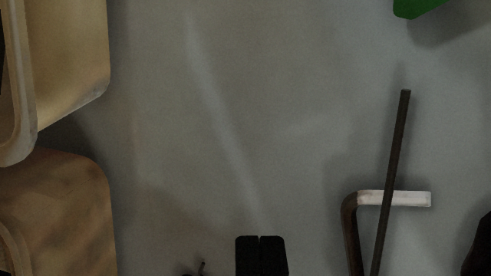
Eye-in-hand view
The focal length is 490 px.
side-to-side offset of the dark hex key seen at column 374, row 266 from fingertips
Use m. right by 0.070 m
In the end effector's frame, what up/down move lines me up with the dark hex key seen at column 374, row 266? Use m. down by 0.077 m
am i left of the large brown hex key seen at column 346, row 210 yep
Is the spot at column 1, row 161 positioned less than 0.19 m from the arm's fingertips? yep
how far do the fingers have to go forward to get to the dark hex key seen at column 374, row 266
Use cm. approx. 7.7 cm
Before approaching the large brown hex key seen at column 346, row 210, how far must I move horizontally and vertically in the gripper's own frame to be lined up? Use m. right by 0.055 m, down by 0.050 m
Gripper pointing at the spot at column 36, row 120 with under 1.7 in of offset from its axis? nope
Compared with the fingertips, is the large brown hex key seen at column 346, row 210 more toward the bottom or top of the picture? top
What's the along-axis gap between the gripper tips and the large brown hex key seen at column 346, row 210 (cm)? approx. 9.2 cm
